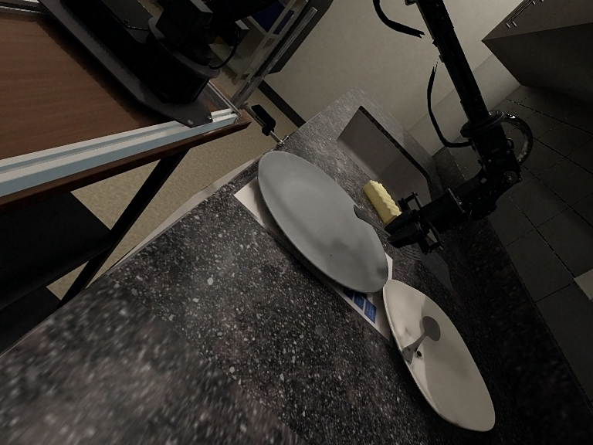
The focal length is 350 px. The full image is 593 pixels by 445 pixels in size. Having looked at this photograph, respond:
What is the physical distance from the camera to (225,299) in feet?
1.05

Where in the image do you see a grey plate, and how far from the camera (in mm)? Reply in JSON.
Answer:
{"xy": [333, 219], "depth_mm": 572}

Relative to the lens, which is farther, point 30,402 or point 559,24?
point 559,24

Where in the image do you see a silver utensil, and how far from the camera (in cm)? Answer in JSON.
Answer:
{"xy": [430, 327], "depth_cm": 55.9}

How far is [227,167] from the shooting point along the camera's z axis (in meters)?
2.26

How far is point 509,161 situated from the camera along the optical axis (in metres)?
0.43

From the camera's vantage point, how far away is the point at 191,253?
32.7 centimetres

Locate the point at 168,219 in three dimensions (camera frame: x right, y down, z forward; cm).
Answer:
(-15.0, -0.3, 41.0)

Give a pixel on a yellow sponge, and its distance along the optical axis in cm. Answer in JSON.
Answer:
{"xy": [377, 201], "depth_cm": 76.4}

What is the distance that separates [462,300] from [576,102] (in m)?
1.01

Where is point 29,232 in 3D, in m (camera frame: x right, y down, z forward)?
(-0.528, 0.021, 0.693)

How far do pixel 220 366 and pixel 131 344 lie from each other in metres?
0.07

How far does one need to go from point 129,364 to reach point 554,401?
2.181 feet

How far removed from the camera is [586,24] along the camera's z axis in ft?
2.66

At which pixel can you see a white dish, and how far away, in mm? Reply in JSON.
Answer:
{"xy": [439, 383], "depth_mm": 473}

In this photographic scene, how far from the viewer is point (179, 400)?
0.777ft

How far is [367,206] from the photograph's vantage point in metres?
0.75

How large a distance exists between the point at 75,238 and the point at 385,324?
663 millimetres

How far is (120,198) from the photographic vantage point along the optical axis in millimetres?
1509

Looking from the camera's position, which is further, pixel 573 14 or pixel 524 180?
pixel 524 180

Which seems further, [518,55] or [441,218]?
[518,55]
